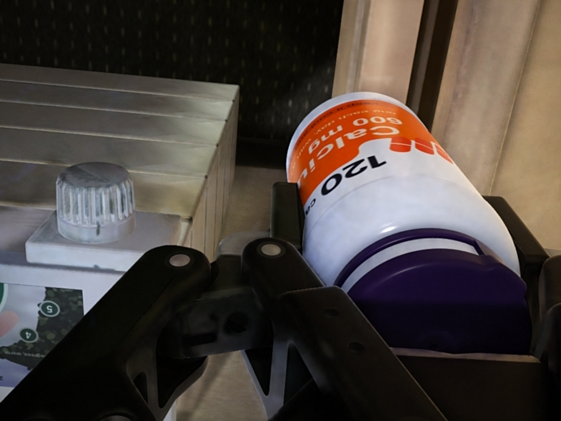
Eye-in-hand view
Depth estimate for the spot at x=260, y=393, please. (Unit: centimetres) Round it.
12 centimeters
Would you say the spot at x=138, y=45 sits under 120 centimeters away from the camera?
yes
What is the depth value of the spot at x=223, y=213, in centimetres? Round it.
64 centimeters
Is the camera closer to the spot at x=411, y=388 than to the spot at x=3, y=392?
yes
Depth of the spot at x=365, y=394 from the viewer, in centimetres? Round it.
8 centimeters
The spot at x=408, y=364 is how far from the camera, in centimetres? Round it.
10 centimeters
